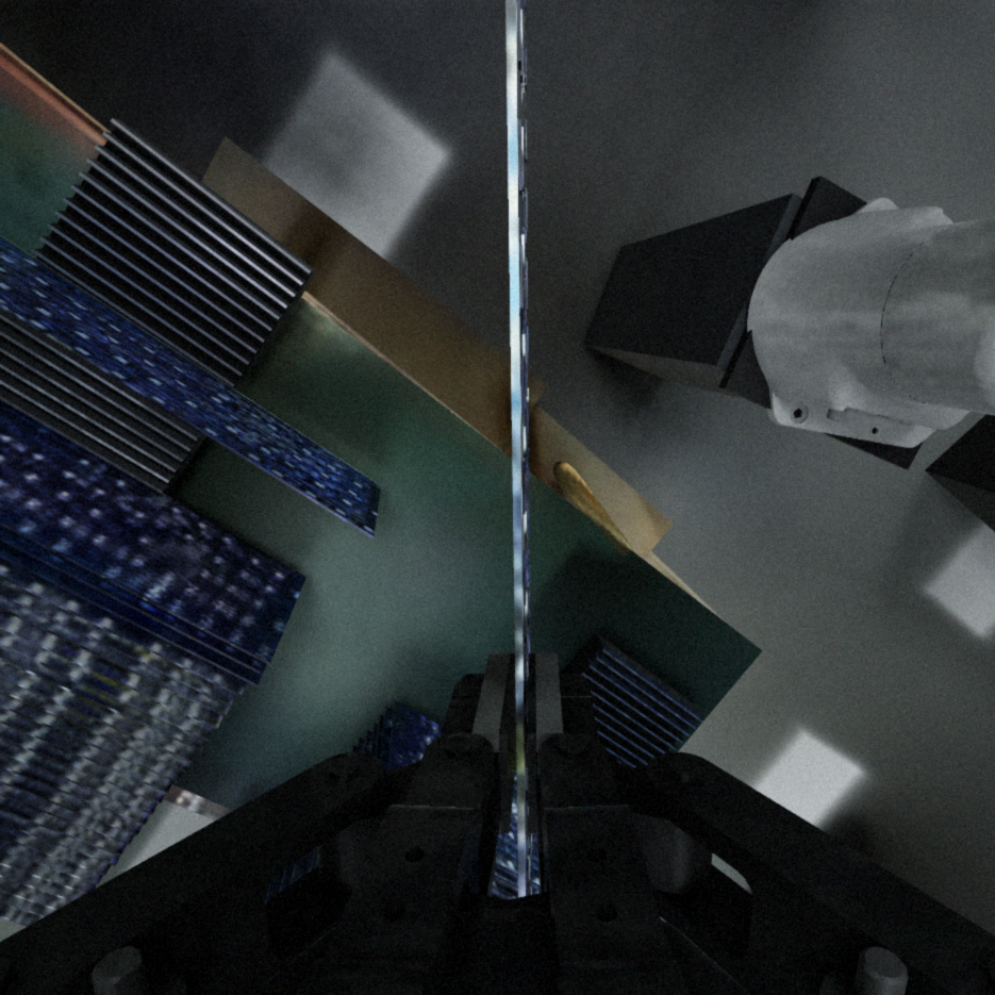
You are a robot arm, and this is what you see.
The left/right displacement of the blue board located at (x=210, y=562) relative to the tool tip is 22.0 centimeters to the left.
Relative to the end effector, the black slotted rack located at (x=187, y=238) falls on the left.
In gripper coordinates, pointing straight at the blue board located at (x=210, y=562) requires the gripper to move down.
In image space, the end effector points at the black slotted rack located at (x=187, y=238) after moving up.
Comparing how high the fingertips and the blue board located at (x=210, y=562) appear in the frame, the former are lower.
